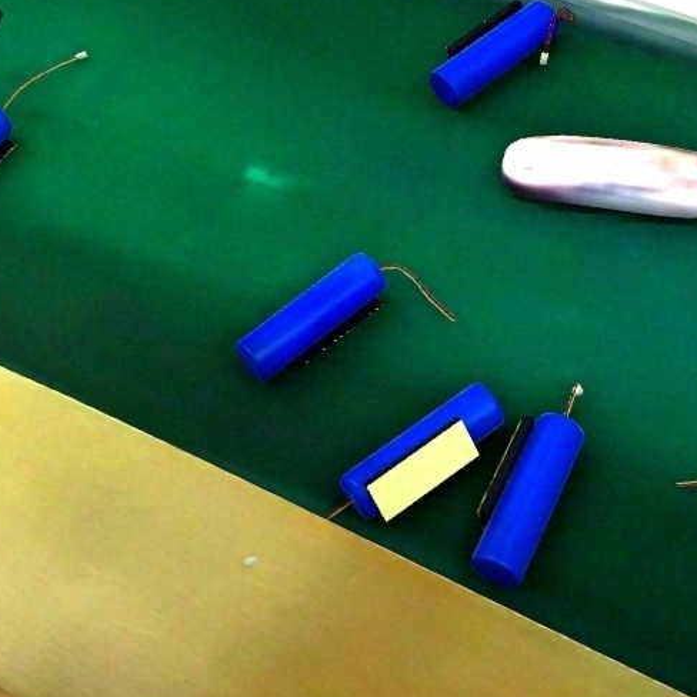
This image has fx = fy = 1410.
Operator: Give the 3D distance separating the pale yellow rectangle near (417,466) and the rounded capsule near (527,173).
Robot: 152 millimetres
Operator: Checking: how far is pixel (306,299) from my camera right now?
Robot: 579 millimetres
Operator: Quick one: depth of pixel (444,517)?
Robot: 539 millimetres
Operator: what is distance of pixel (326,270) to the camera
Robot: 616 millimetres
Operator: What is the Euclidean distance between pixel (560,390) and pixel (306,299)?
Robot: 110 millimetres
